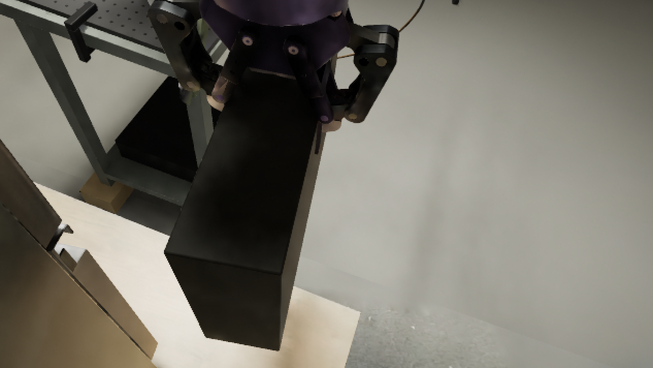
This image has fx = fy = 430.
From where the picture was taken, the surface at x=257, y=96 is about 290 mm away.
The surface at x=471, y=189 sits 1878 mm from the camera.
Seen from the camera, the surface at x=371, y=73 lies at a depth of 247 mm.
The surface at x=21, y=344 sits 236 mm from the camera.
Between the surface at x=355, y=351 and the surface at x=24, y=119, the greater distance from the camera belongs to the surface at x=24, y=119.
As the crow flies, the surface at x=471, y=189 to the surface at x=257, y=96 is 1730 mm.
